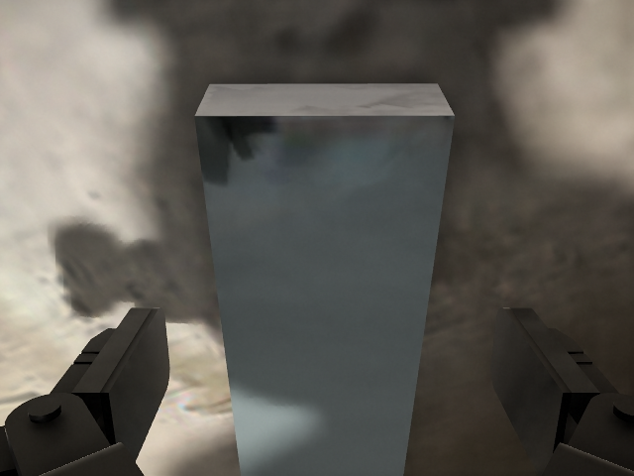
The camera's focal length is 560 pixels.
Q: Along the approach vector, what's the offset from the TCP to pixel x=356, y=416, in cm? Answer in a sentence.
A: The gripper's remaining advance to be level with pixel x=356, y=416 is 0.7cm.
Q: What depth does the camera see pixel x=265, y=399 at, in cm? Answer in a sentence.
A: Seen from the camera, pixel x=265, y=399 lies at a depth of 15.5cm.
Q: Sighting down the gripper, is pixel x=265, y=399 within 4cm of that line?
A: yes
Q: What horizontal-and-vertical displacement aligns the gripper with pixel x=376, y=446, in cm? Answer in a sentence.
A: In the plane at right angles to the fingers, the tool must move to align with pixel x=376, y=446 by 1.4cm right and 4.4cm down.
Q: how far is pixel x=356, y=416 off the gripper centerline, left or right, in cm? Answer in a sentence.
A: Laterally, pixel x=356, y=416 lies away from the gripper tips by 0.8cm right.
